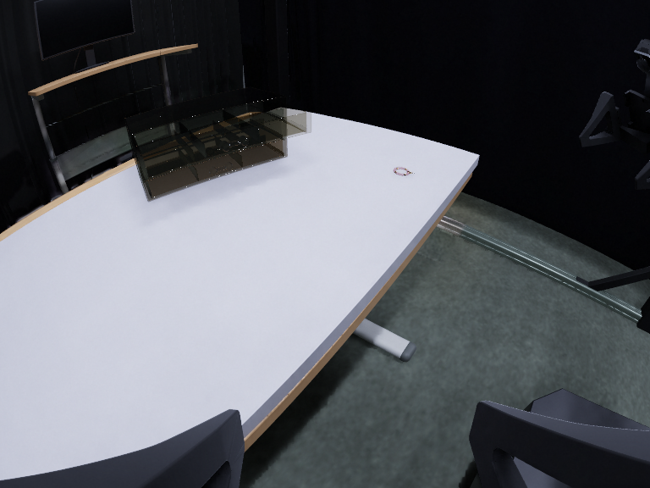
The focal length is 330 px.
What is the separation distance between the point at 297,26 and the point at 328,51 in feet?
0.822

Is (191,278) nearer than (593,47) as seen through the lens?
Yes

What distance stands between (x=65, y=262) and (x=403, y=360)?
82.5cm

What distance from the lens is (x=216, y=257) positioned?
0.328 meters

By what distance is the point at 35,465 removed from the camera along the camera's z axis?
0.447 ft

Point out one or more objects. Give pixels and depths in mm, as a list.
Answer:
- smoky clear storage box [245, 127]: 374 mm

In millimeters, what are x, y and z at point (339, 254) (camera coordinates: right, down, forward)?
(15, 11, 331)

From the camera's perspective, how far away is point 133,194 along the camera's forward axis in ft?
1.450

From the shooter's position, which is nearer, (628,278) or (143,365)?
(143,365)

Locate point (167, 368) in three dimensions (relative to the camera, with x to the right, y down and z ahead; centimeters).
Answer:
(-12.2, 9.6, 22.3)

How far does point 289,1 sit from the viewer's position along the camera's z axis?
139.2 cm

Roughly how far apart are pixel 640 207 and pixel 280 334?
142.8cm

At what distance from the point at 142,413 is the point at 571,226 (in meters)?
1.535

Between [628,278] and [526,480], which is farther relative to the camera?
[628,278]

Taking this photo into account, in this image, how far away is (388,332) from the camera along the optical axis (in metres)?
0.924

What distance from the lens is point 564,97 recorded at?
2.929ft

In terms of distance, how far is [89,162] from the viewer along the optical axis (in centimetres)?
148.0

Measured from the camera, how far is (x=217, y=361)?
0.231 meters
